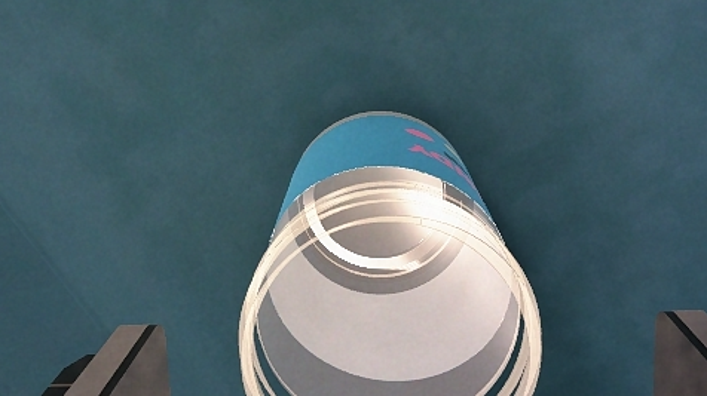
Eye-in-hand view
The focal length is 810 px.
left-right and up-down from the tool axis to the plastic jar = right by 0.8 cm, up by 0.6 cm
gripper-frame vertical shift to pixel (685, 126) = up by 2.5 cm
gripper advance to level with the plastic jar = 1.4 cm
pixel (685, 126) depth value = 24.5 cm
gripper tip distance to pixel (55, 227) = 14.7 cm
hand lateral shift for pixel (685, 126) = right by 8.7 cm
